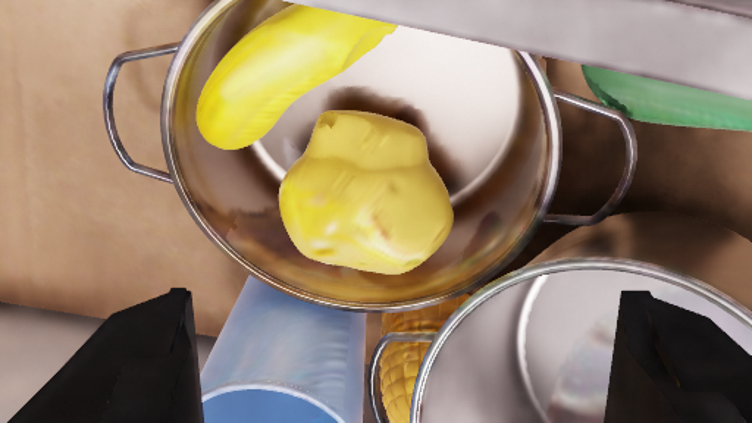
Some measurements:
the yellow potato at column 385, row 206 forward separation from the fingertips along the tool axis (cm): 10.5
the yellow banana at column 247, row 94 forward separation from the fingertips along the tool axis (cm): 10.4
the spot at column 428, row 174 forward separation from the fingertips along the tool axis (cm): 11.6
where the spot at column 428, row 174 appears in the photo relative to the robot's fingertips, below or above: above
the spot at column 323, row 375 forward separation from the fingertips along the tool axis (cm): 8.9
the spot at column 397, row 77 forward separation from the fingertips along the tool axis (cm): 12.9
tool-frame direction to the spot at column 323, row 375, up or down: down
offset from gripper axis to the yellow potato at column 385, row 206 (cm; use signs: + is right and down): [-0.1, 2.2]
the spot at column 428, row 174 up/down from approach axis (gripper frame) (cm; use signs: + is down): 1.8
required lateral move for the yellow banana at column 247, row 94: left
